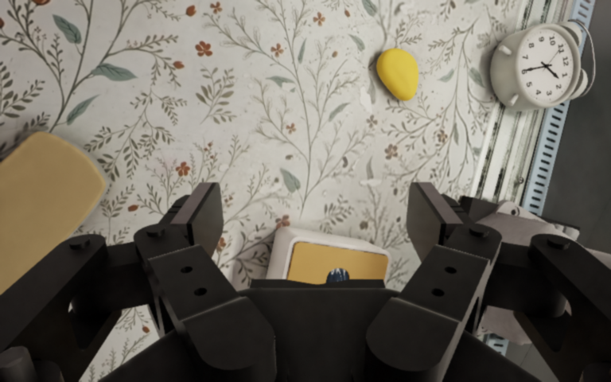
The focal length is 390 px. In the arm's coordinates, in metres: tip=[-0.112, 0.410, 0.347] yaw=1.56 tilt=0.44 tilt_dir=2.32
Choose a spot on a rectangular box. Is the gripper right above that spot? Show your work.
Rectangular box: at (275, 269)
Going straight down, the gripper lands at: (227, 171)
Offset right in the image: about 0.045 m
Offset up in the image: about -0.106 m
Image right, in the arm's axes = (cos(yaw), sin(yaw)) = (cos(1.56), sin(1.56)) = (0.011, 1.000)
Image up, in the arm's axes = (-sin(yaw), cos(yaw)) = (-1.000, 0.011)
Move = offset right * image right + offset up * image up = 0.045 * (0.011, 1.000) + (-0.106) * (-1.000, 0.011) = (0.106, 0.044) m
New position = tip + move = (-0.112, 0.410) + (0.106, 0.044) = (-0.006, 0.454) m
Distance to move = sqrt(0.106^2 + 0.044^2) = 0.115 m
Lined up (within 0.02 m)? 0.115 >= 0.02, so no
